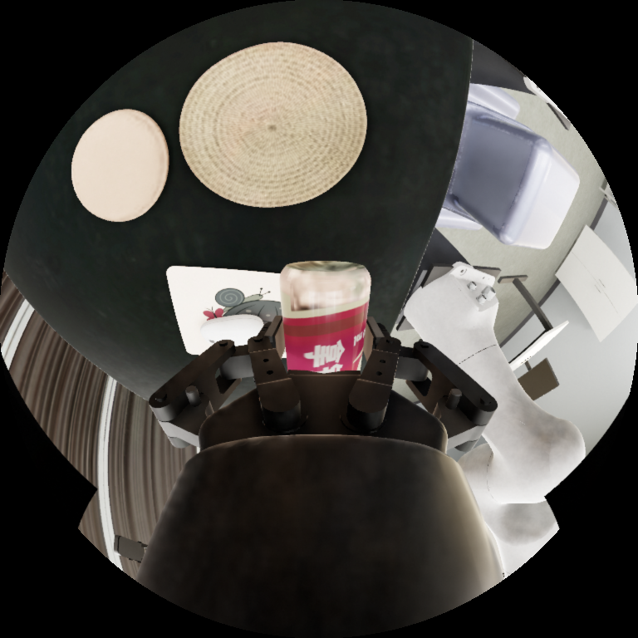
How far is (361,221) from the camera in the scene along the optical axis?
0.749 ft

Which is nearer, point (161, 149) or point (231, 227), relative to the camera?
point (161, 149)

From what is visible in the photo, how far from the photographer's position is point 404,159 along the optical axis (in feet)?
0.56

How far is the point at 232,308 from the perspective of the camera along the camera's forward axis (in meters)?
0.29

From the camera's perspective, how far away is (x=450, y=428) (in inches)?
2.49

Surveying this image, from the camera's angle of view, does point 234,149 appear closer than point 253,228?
Yes

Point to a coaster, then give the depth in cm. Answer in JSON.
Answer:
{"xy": [131, 159], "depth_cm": 10.7}

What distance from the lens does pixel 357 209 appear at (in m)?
0.22

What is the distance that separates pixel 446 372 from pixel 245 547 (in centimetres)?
9.5

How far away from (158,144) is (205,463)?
224mm

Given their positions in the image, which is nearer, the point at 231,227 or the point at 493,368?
the point at 231,227

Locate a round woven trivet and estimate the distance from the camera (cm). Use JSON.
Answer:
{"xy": [248, 154], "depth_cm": 14.1}

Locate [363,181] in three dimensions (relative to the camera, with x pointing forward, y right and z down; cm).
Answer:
(18.9, 4.5, -13.9)

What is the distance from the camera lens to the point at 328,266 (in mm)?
148

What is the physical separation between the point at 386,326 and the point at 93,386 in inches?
44.83

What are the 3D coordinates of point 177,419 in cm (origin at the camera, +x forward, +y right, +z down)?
(6.6, -5.4, 3.8)

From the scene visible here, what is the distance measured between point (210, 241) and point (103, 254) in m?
0.15

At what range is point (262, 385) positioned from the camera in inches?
2.68

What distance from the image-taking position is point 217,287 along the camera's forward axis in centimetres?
25.9
